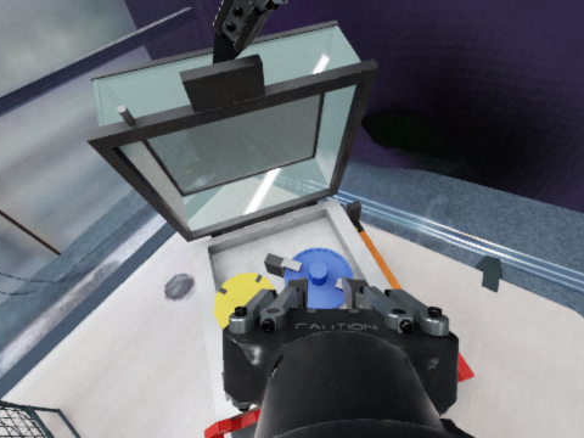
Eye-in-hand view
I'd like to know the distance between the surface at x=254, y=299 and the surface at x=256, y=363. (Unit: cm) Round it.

~4 cm.

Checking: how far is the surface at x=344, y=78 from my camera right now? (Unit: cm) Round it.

~22 cm.

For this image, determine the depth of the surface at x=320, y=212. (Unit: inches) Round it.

~16 in.

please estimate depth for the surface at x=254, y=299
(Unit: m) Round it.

~0.13 m.

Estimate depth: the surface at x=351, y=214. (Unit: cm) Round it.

~42 cm.

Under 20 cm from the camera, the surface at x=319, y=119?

No.

